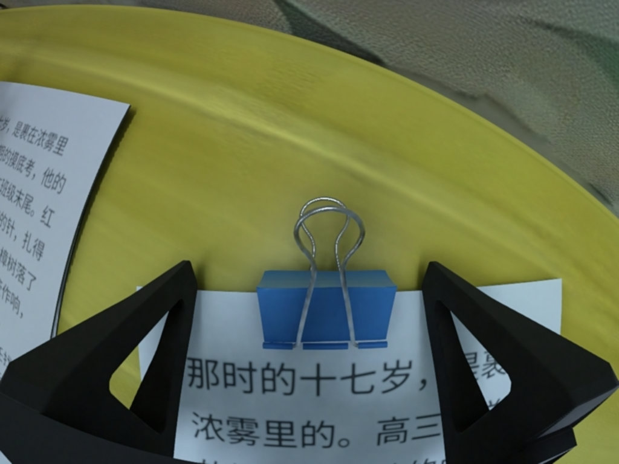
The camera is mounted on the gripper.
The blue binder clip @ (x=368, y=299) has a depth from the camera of 106 mm.
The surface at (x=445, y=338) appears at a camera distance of 96 mm.
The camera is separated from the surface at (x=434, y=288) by 103 mm.
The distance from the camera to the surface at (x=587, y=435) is 106 mm.
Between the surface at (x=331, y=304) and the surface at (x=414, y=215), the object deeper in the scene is the surface at (x=414, y=215).
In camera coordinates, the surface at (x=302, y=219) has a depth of 88 mm.
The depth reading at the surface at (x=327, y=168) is 132 mm.
